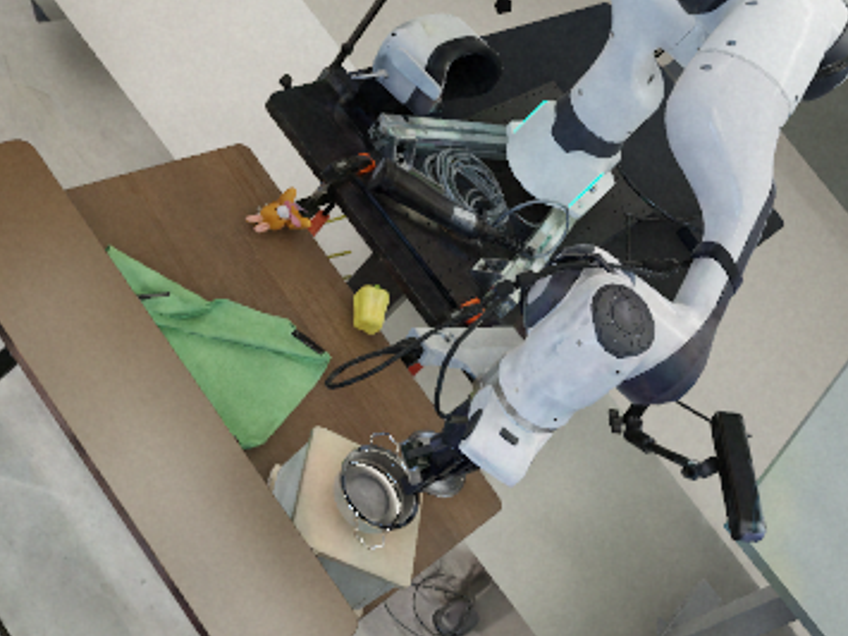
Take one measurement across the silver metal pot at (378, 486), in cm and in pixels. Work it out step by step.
Actual size: about 10.0 cm
Edges: (348, 453), (403, 526)
Size in pixels = sqrt((403 - 348)^2 + (526 - 453)^2) = 91 px
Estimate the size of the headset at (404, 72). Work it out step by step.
Actual size: about 20.5 cm
Edges: (358, 89), (485, 43)
Size in pixels = sqrt((485 - 358)^2 + (89 - 43)^2) = 135 px
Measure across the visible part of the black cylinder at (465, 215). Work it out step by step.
Actual size: about 26.7 cm
Edges: (375, 170), (537, 251)
Size in pixels = sqrt((537 - 375)^2 + (251 - 170)^2) = 181 px
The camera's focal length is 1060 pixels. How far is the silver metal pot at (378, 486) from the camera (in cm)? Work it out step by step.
Depth = focal length * actual size / size in pixels = 1060 * 10.0 / 91 = 116.5 cm
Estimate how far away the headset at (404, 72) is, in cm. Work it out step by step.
Depth = focal length * actual size / size in pixels = 1060 * 20.5 / 135 = 161.0 cm
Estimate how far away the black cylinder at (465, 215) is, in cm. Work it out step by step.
Depth = focal length * actual size / size in pixels = 1060 * 26.7 / 181 = 156.4 cm
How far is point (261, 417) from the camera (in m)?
1.293
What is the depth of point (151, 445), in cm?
104.5
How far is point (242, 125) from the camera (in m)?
2.591
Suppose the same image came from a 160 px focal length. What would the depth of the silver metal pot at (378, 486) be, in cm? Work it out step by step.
Depth = focal length * actual size / size in pixels = 160 * 10.0 / 91 = 17.6 cm
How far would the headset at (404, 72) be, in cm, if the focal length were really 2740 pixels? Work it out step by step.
Depth = focal length * actual size / size in pixels = 2740 * 20.5 / 135 = 416.1 cm
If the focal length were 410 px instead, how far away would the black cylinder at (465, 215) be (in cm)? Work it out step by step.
Depth = focal length * actual size / size in pixels = 410 * 26.7 / 181 = 60.5 cm
